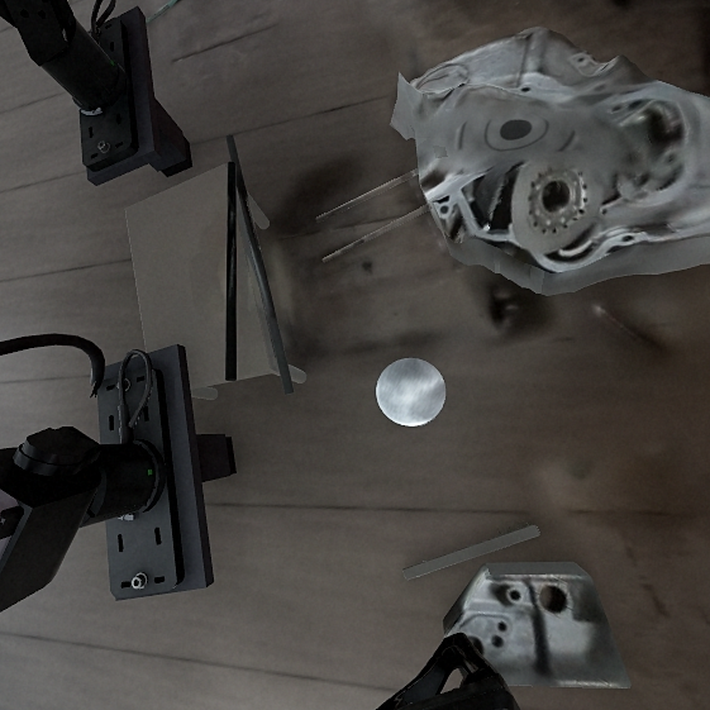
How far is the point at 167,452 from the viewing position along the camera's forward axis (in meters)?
0.310

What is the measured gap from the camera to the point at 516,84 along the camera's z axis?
0.395 m

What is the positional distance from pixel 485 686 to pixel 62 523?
23.4 cm

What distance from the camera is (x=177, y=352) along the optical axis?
33.6 cm

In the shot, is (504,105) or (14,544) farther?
(504,105)

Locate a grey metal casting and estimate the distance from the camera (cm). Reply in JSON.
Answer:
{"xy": [534, 624], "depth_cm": 30.8}

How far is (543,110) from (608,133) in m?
0.065

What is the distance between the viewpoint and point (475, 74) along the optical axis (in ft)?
1.358

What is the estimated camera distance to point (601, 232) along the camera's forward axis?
1.075ft

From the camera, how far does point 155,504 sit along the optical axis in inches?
11.63

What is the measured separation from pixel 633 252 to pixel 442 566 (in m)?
0.335

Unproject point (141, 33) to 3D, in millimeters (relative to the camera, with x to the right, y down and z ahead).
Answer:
(-268, -397, 441)

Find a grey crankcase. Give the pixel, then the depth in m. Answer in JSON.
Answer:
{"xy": [519, 161], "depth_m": 0.336}

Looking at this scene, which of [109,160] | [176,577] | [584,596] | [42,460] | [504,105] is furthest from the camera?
[109,160]

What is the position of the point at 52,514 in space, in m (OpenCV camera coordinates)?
(-0.171, 0.091, 0.183)

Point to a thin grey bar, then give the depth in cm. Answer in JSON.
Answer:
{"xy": [425, 566], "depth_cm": 35.1}

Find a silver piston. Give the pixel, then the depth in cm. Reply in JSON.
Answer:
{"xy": [420, 398], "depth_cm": 32.2}

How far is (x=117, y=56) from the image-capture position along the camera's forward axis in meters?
0.427

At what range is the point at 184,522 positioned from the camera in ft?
0.979

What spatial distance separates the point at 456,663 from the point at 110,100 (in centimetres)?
61.2
